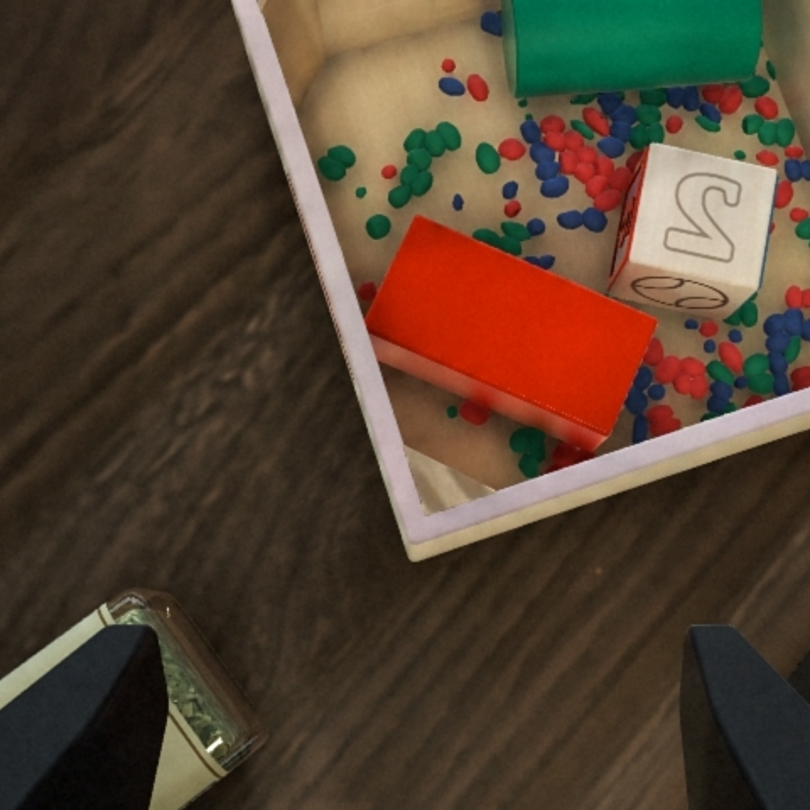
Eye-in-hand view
How much approach distance remains between the fingertips and the red block @ (451, 294)?
Answer:
0.159 meters along the approach axis.
By how much, and which way, is the block @ (724, 220) off to the side of the gripper?
Answer:
0.056 meters right, approximately.
So is the loose beads @ (621, 118) left of the fingers, or right of them?
Answer:
I'd say right.
Relative to the TCP, is the surface at (289, 140) off to the right? (yes/no)
Answer:
No.
